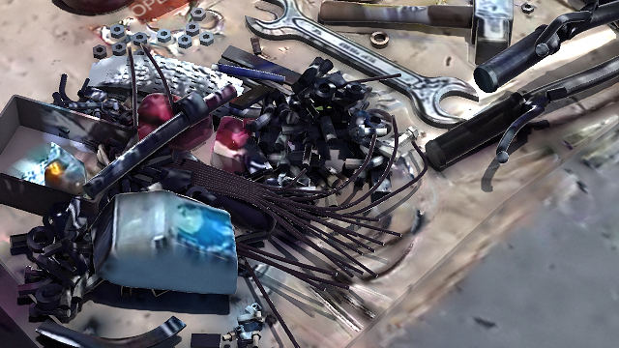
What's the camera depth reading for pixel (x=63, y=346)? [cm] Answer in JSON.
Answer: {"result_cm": 184}
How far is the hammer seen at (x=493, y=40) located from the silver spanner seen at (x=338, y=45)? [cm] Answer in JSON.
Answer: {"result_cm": 18}
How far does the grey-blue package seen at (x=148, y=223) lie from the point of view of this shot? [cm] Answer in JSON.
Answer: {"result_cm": 181}
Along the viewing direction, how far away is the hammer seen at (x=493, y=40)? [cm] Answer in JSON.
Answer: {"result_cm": 205}
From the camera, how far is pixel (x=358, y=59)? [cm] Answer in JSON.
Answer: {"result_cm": 208}
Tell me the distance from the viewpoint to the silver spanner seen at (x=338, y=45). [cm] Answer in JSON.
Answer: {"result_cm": 209}
